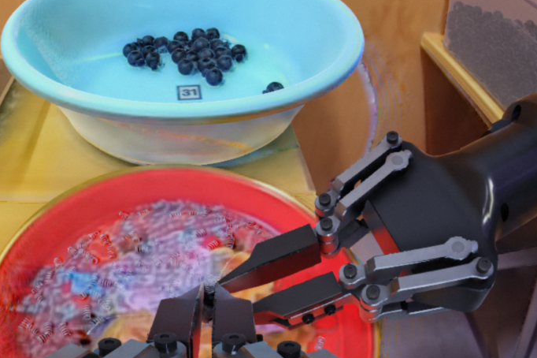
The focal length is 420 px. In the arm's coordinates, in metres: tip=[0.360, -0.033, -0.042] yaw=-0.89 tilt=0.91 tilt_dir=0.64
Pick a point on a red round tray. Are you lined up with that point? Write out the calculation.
Red round tray: at (174, 187)
Where the gripper would land if lowered straight down: (209, 311)
Offset right in the image: about -0.027 m
Offset up in the image: about 0.114 m
Image right, in the arm's axes = (cos(yaw), sin(yaw)) = (cos(-0.89), sin(-0.89)) = (0.629, -0.777)
Image up, in the arm's axes = (-sin(yaw), cos(yaw)) = (0.777, 0.629)
Move = offset right * image right + offset up * image up = -0.027 * (0.629, -0.777) + 0.114 * (0.777, 0.629) = (0.072, 0.093) m
Goal = tip + move = (0.360, -0.033) + (0.072, 0.093) = (0.432, 0.060) m
Length of the move = sqrt(0.072^2 + 0.093^2) = 0.118 m
Lined up (within 0.02 m)? 0.118 >= 0.02, so no
